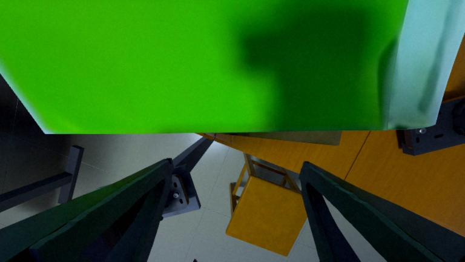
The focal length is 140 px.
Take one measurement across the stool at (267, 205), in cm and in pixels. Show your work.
Physical size ≈ 47.9 cm
Edge pixels: (229, 191), (305, 220)
Size in the image = √((305 - 229)² + (220 - 191)²) = 81 px
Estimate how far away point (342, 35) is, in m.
0.069
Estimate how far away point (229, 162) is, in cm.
108.6
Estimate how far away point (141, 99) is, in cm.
7.7
